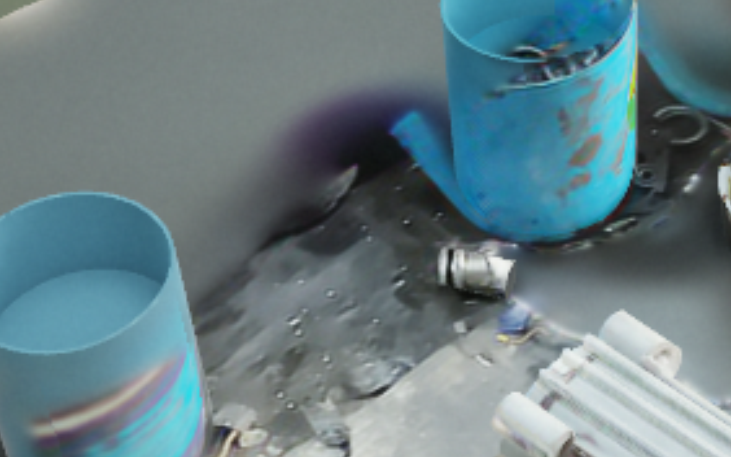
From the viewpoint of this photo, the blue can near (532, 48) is 1.145 m away.
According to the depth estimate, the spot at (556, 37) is 1.150 m from the camera.
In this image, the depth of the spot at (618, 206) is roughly 1.150 m.
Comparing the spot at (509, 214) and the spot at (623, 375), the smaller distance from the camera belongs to the spot at (623, 375).
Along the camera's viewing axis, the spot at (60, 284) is 1.051 m out.
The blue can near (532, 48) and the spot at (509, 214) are 0.092 m apart.
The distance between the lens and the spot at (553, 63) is 1.056 m.
